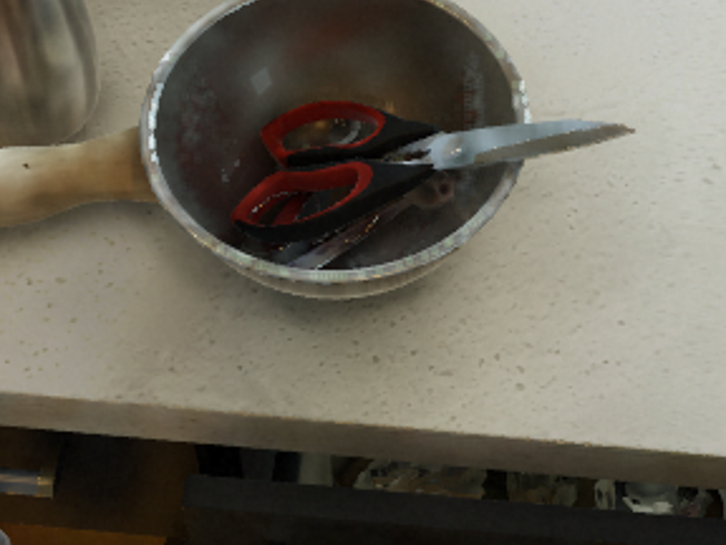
How far is the red handled utensil @ x=472, y=152 from where the picture was taken, in m? Just the number.
Answer: 0.904
Estimate how far from the lens the point at x=709, y=39 is. Measure in m. Just the number.
Answer: 1.040
Going by depth from the camera, is the point at x=102, y=6 the nearer one relative to the point at x=649, y=377?
Answer: No
Tell me the distance between the point at x=659, y=460 and the red handled utensil @ x=472, y=152. Measure in m. Just the number.
Answer: 0.181
how far away is the point at x=381, y=447 from the camera in this shot
Measure in m. Just the number.
Answer: 0.921
Give me the range from the camera to the point at x=659, y=460. Measure in m. Just the number.
Answer: 0.898
